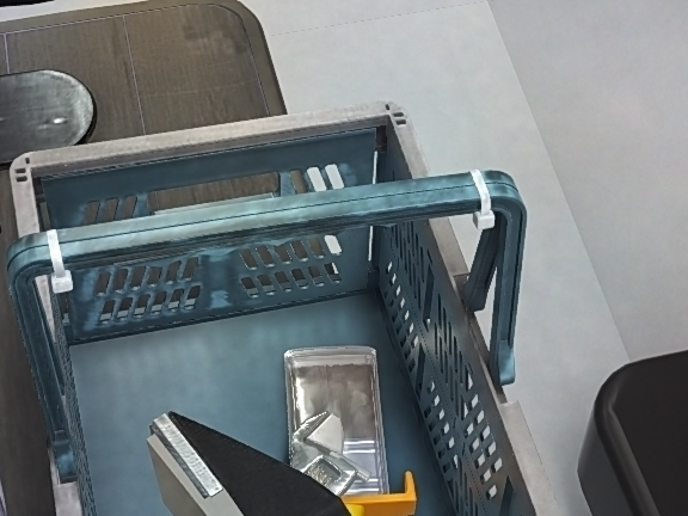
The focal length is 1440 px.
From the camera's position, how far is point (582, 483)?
4.813 ft

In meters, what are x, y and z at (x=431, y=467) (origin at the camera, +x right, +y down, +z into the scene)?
(0.046, 0.110, 0.759)

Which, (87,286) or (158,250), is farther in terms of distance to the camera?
(87,286)

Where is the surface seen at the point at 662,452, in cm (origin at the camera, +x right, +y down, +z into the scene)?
(29.9, 18.2, 136.0)

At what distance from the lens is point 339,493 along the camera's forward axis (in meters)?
0.722

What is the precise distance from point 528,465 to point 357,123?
0.679 feet

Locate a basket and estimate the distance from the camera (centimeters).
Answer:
(231, 368), 79.4 centimeters

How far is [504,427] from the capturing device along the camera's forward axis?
0.607 metres

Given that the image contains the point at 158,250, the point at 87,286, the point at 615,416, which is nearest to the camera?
the point at 158,250

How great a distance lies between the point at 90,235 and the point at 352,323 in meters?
0.312

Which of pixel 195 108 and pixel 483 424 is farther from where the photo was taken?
pixel 195 108

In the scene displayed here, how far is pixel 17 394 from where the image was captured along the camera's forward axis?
0.786 metres

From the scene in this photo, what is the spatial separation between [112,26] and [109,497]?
1.179 ft

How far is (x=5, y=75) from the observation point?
3.048 ft

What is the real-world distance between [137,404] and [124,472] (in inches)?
1.66

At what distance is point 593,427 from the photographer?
140.5cm

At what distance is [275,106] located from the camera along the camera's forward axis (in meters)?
0.924

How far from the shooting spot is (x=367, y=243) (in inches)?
31.21
